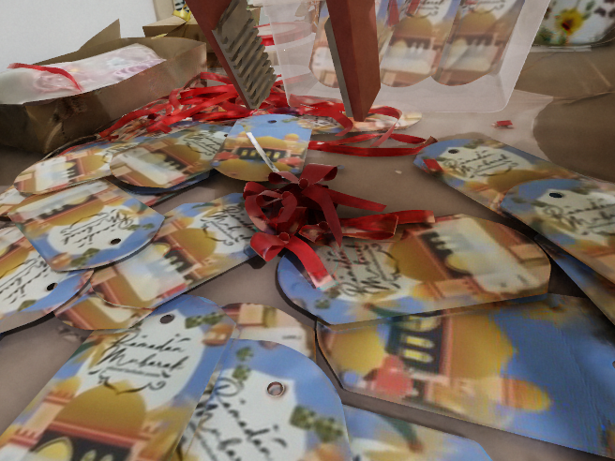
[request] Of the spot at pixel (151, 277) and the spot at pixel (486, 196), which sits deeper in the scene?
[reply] the spot at pixel (486, 196)
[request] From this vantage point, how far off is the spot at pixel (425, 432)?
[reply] 11.5 centimetres
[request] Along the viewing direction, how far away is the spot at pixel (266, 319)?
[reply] 14.7 centimetres
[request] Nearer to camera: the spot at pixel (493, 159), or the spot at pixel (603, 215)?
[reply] the spot at pixel (603, 215)
